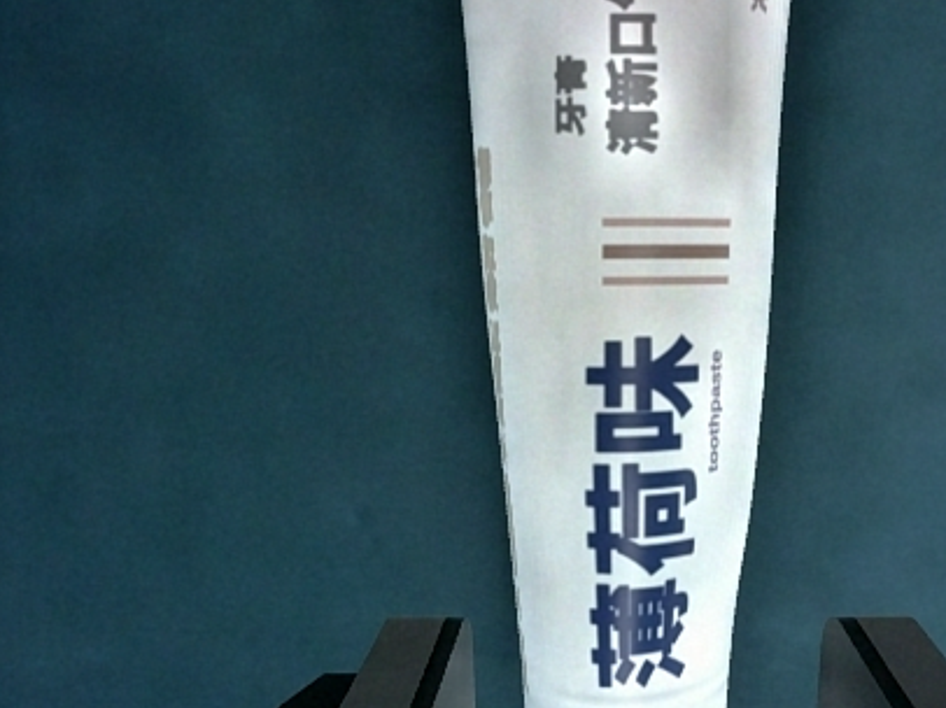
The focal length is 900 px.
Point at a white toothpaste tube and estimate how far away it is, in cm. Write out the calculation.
Pixel: (655, 180)
Edges: (494, 372), (764, 372)
Apparent size = 764 - 494 = 270 px
Physical size: about 4.1 cm
Distance = focal length * physical size / apparent size = 900 * 4.1 / 270 = 13.7 cm
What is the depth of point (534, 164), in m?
0.128
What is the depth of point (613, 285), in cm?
12.8
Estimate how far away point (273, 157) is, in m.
0.149
